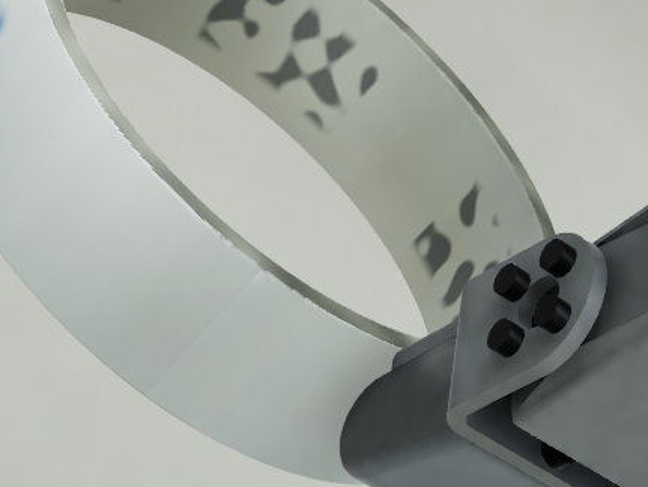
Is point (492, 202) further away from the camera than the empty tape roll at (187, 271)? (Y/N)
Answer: Y
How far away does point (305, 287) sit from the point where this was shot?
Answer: 376 mm
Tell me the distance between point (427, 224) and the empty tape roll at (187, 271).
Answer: 77 mm
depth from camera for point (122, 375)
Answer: 381 mm
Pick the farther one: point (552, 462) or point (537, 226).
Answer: point (537, 226)
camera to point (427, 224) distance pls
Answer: 445 mm
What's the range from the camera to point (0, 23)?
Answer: 389 mm
